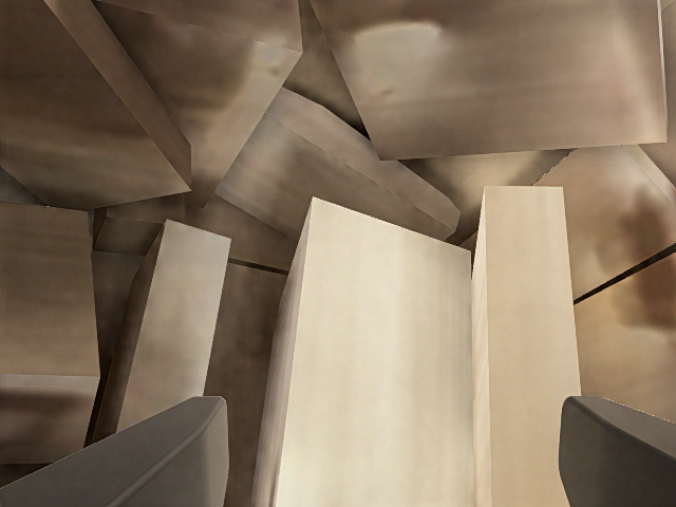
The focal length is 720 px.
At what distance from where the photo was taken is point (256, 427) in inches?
9.17

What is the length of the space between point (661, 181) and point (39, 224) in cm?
17.6

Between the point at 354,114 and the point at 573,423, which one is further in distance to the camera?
the point at 354,114

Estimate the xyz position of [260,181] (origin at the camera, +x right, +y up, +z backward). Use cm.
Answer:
(-2.7, 2.5, -24.9)

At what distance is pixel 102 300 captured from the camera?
0.228m

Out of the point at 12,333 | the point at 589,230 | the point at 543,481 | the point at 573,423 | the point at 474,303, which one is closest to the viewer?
the point at 573,423

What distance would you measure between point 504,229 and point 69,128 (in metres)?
0.109

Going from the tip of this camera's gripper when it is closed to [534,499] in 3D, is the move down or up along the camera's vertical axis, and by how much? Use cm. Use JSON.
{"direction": "down", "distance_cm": 2.0}

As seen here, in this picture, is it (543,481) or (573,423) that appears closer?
(573,423)

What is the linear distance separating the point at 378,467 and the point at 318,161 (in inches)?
4.15

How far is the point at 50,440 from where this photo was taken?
154 mm

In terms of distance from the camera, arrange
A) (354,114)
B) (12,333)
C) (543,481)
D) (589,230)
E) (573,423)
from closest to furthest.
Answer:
(573,423), (543,481), (12,333), (589,230), (354,114)

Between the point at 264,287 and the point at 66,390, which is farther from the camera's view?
the point at 264,287

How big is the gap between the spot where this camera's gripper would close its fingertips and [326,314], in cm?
8.5

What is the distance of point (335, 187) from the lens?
0.239 metres

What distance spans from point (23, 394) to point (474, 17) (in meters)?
0.138

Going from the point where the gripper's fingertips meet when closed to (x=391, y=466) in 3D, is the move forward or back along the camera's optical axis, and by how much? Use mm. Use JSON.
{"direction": "forward", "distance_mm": 75}

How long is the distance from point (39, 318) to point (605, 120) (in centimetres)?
15.3

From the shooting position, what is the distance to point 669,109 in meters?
0.212

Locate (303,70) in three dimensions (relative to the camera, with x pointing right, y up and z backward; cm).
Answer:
(-1.1, 6.1, -23.8)

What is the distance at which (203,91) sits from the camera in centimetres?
19.8

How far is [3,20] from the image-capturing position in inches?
5.66

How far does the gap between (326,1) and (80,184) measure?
0.280 feet

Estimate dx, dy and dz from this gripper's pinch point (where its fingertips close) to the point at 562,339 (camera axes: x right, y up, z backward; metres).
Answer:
(0.037, 0.007, -0.050)

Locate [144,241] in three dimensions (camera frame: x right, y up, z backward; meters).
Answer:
(-0.062, 0.004, -0.230)

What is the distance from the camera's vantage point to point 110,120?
17.7 centimetres

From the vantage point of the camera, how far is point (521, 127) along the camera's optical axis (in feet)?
0.678
